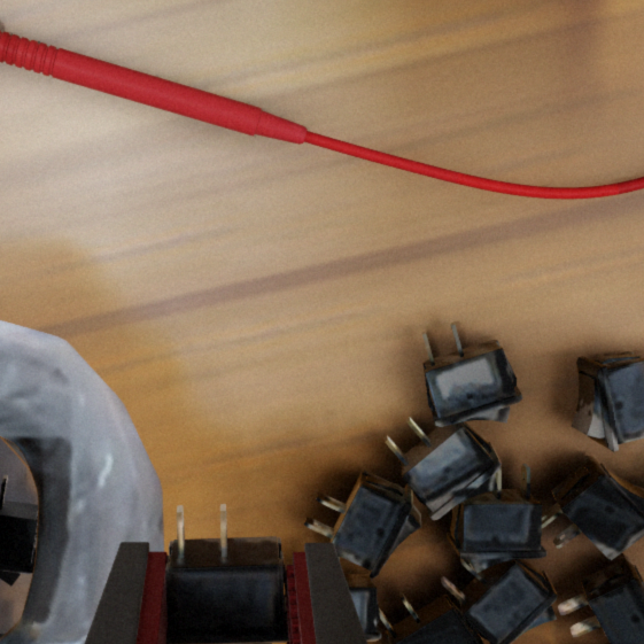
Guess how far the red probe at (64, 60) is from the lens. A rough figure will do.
That's 25 centimetres.
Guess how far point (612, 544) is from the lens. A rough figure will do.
That's 28 centimetres.
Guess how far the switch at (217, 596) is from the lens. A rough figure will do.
That's 18 centimetres.
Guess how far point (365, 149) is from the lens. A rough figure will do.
That's 27 centimetres.
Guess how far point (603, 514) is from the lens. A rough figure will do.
That's 28 centimetres.
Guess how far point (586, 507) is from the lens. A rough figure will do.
That's 28 centimetres.
